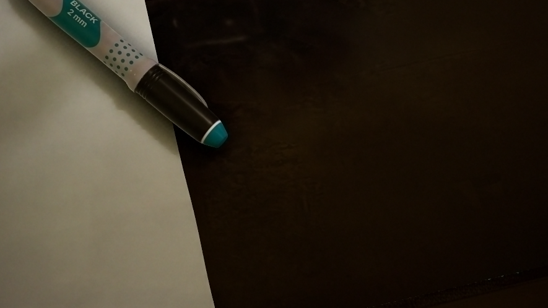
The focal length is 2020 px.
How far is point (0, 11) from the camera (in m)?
1.061
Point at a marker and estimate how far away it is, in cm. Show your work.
Location: (126, 55)
Edges: (73, 38), (94, 13)
Apparent size = √((94 - 73)² + (38 - 13)²) = 33 px
Actual size ≈ 1.7 cm
Distance = focal length · actual size / apparent size = 2020 · 1.7 / 33 = 104.1 cm
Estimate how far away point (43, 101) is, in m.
1.048
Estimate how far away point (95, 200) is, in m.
1.034
